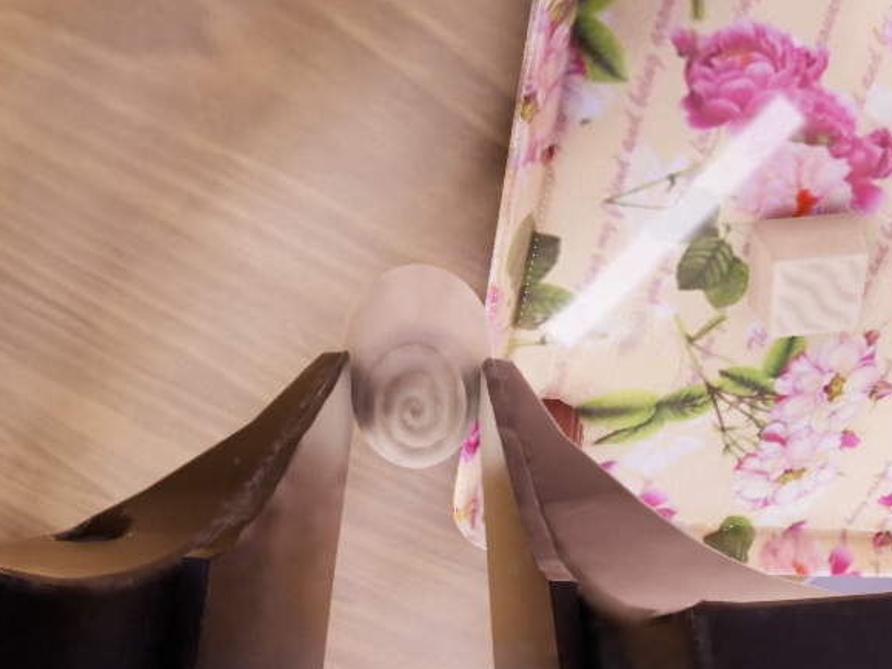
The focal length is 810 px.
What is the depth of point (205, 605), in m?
0.064
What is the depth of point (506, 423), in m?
0.111
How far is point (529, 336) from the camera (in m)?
0.215
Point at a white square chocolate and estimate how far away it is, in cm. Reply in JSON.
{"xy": [818, 259], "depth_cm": 17.8}
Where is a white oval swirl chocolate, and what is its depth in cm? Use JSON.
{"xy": [413, 352], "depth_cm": 13.3}
